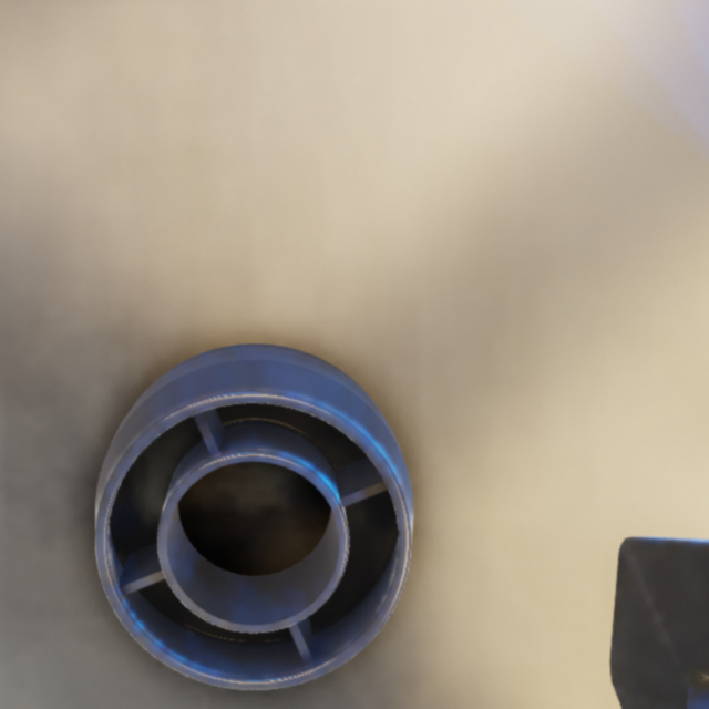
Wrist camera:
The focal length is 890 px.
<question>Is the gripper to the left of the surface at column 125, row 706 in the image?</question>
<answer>no</answer>
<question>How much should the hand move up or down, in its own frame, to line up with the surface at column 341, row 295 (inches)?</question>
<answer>It's 0.9 inches up.</answer>
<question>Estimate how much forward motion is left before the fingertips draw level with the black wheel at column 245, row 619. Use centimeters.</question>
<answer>Looks like 2.7 centimeters.</answer>
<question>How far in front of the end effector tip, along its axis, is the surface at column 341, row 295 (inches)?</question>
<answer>The surface at column 341, row 295: 1.9 inches.</answer>
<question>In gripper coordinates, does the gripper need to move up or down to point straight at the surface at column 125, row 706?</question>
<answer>It's down in the gripper's frame.</answer>
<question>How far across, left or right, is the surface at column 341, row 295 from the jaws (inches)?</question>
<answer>Best guess: 0.5 inches to the right.</answer>
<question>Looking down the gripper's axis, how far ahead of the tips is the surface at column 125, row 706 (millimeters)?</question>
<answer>Approx. 48 millimeters.</answer>
